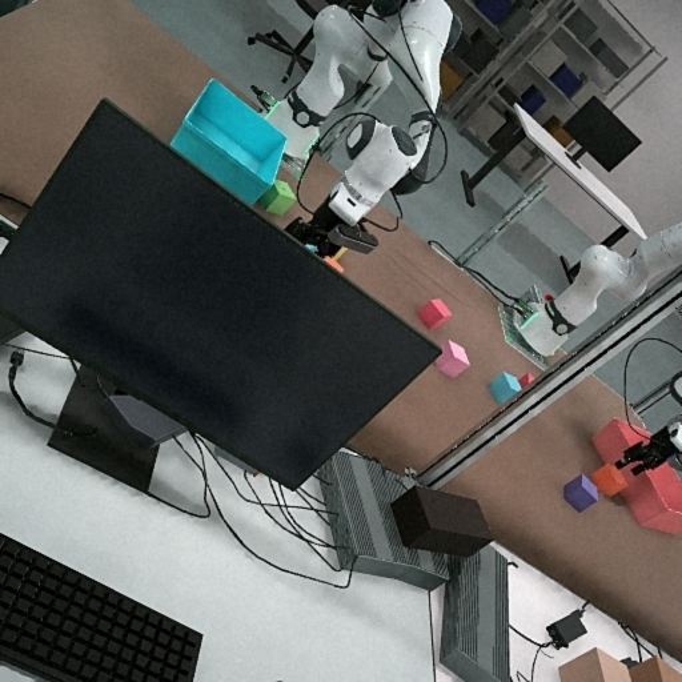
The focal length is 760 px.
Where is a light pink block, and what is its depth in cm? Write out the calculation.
Pixel: (446, 362)
Endpoints: (444, 373), (460, 346)
Size in the image = √((460 − 444)² + (373 − 346)²) = 31 px
True size ≈ 8.3 cm
Depth = focal length × true size ÷ size in the image = 760 × 8.3 ÷ 31 = 203.5 cm
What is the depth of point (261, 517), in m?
1.20
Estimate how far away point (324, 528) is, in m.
1.28
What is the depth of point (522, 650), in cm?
143.8
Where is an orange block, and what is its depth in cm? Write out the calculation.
Pixel: (614, 477)
Endpoints: (601, 467), (616, 492)
Size in the image = √((616 − 601)² + (492 − 467)²) = 29 px
True size ≈ 8.5 cm
Depth = focal length × true size ÷ size in the image = 760 × 8.5 ÷ 29 = 222.8 cm
